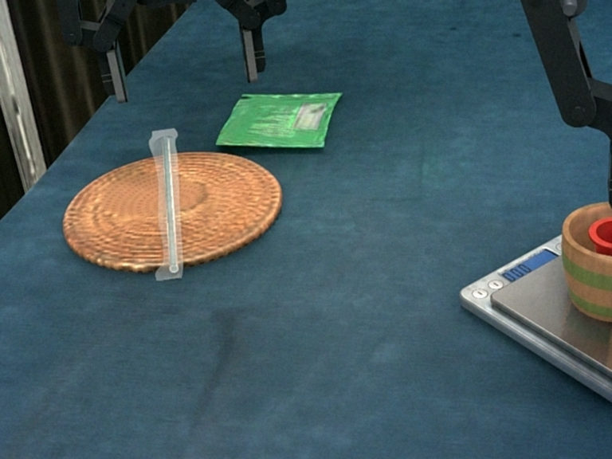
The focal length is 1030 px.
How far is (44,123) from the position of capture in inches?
46.27

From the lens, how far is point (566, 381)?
551 mm

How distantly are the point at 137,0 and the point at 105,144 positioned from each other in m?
0.217

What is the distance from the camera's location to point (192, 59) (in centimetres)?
97.4

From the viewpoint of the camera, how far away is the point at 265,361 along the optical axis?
589 mm

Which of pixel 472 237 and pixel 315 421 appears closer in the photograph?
pixel 315 421

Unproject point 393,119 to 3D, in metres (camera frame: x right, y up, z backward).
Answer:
(0.070, 0.089, -0.830)

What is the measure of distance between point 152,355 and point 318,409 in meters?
0.112

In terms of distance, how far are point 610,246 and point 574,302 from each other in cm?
4.2

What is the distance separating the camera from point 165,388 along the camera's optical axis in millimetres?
577

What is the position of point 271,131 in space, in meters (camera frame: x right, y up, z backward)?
(-0.028, 0.078, -0.818)

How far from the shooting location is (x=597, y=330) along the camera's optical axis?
0.556 metres

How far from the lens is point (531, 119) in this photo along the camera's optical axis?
0.806 metres

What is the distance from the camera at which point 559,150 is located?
0.761 m

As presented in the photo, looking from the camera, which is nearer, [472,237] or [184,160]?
[472,237]

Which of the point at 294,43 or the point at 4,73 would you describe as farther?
the point at 4,73

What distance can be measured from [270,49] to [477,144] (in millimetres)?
276
